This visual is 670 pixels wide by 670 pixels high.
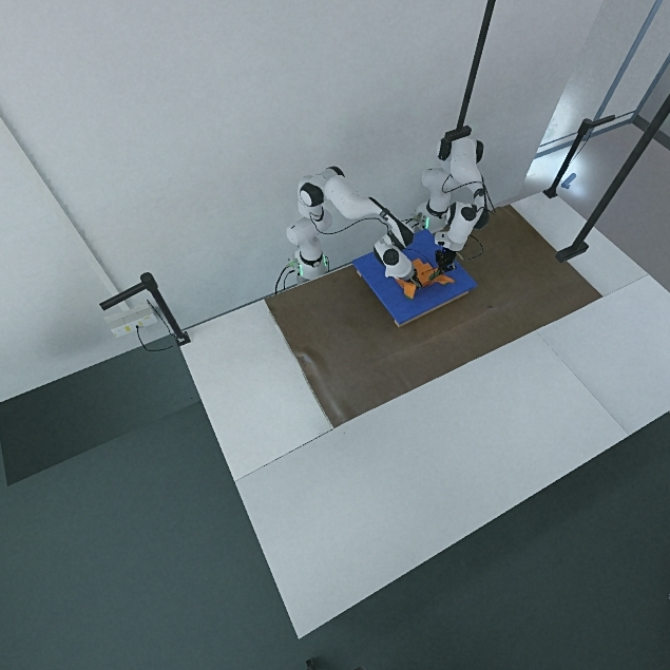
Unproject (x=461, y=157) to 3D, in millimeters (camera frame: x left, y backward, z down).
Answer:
(-558, -1971, -780)

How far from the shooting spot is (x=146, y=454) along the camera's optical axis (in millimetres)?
2648

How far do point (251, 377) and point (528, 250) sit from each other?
166.9cm

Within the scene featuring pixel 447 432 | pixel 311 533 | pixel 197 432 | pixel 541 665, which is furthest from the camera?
pixel 197 432

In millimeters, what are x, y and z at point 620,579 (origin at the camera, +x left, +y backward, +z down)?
(-1511, -2266, 1293)

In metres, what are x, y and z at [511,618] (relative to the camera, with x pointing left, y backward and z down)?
(-0.892, -2.180, 1.438)

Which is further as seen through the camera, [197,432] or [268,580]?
[197,432]

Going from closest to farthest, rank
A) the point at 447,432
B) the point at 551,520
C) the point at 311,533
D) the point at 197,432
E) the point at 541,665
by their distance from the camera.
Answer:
the point at 311,533
the point at 447,432
the point at 541,665
the point at 551,520
the point at 197,432

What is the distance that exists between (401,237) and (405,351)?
1.897 ft

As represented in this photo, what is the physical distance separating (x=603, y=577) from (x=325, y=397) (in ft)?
5.868

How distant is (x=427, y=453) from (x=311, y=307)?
3.028 feet

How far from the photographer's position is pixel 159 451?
2.658 m

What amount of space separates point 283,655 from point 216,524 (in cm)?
72.3

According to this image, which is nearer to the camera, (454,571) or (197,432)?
(454,571)

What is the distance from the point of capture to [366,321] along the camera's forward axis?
2.241 m

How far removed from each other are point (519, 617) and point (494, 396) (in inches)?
46.59

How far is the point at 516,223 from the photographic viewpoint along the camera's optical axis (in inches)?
102.23

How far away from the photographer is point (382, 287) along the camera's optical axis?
2.245m

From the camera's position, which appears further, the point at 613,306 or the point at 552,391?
the point at 613,306

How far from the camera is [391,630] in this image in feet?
7.092

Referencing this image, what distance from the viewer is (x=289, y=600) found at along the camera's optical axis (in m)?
1.597

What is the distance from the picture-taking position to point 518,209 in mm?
2664

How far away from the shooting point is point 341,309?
2.280 m
